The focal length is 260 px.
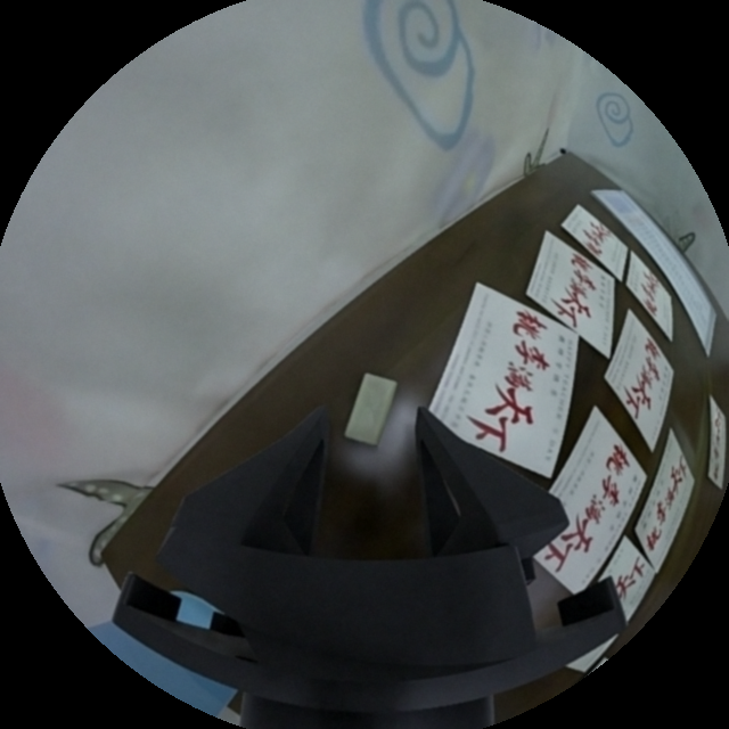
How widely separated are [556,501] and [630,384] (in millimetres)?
201

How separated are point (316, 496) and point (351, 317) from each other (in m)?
0.109

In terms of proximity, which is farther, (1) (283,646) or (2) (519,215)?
(2) (519,215)

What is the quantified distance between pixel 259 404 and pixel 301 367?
34 millimetres

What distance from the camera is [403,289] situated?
17.2cm

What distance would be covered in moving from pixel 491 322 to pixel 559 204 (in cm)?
24.5

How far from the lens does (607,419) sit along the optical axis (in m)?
0.132

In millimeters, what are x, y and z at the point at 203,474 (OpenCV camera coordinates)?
(-98, 67, 130)

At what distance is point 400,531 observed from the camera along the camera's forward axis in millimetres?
118

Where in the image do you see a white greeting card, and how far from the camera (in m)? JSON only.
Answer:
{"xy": [558, 286], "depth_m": 0.171}

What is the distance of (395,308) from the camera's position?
0.546ft

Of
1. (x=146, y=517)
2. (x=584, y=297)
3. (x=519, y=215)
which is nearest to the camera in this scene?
(x=146, y=517)

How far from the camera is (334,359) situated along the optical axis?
0.155m

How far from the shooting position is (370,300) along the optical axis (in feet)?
0.555

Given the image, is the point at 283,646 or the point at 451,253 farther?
the point at 451,253

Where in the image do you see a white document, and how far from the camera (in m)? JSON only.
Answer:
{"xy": [615, 202], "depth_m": 0.238}

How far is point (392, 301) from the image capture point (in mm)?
168

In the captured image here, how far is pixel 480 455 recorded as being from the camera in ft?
0.216

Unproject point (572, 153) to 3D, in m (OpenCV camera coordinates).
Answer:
(0.475, -0.483, 0.326)

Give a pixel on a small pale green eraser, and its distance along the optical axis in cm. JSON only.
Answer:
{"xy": [368, 408], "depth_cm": 13.5}
